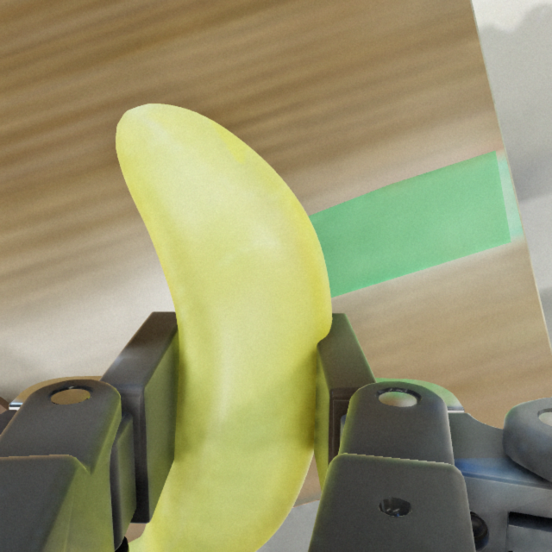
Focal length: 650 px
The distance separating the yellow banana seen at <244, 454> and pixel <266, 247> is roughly 3.4 centimeters.
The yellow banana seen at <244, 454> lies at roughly 10.6 centimeters from the camera.
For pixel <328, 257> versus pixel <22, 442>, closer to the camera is pixel <22, 442>.
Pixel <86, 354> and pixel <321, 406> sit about 9.4 centimeters from each other.
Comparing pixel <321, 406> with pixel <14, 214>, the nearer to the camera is pixel <321, 406>.
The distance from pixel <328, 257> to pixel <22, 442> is 10.9 centimeters.
